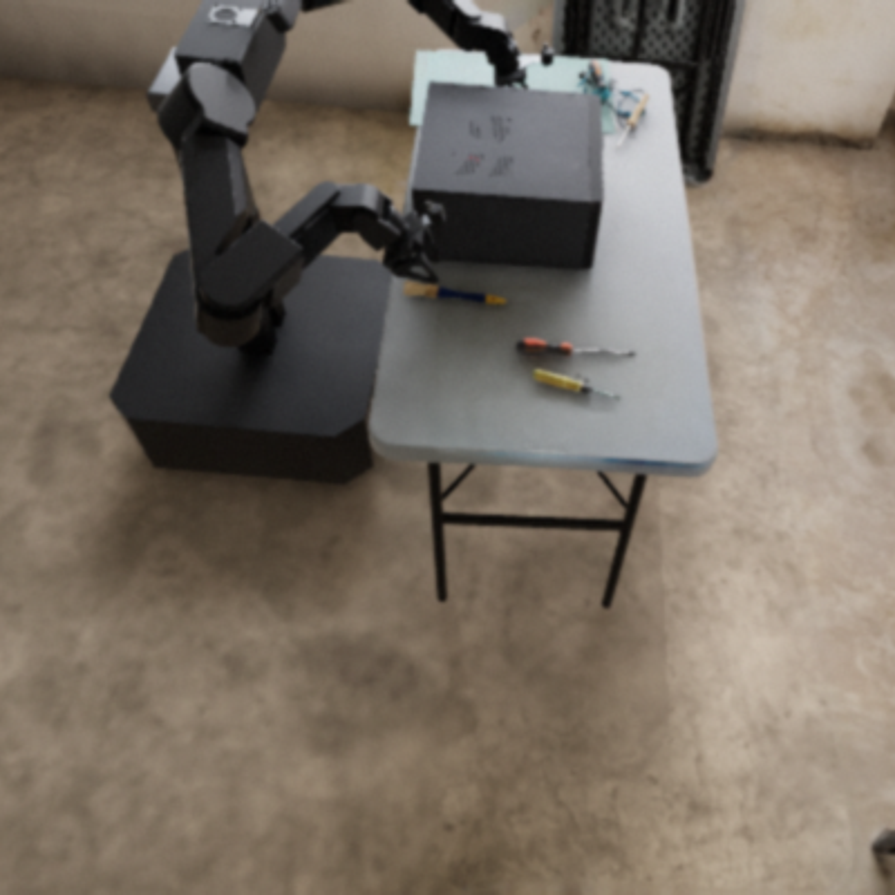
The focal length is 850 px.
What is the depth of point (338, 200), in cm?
142.5
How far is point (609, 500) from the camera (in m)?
2.27
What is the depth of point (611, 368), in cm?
159.0
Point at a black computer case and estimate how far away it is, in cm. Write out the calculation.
Pixel: (495, 195)
Opposite edges: (414, 169), (603, 183)
Apparent size = sqrt((603 - 414)^2 + (183 - 169)^2) = 190 px
Physical size: about 35.8 cm
Distance from the camera = focal length * physical size / apparent size = 850 * 35.8 / 190 = 160.2 cm
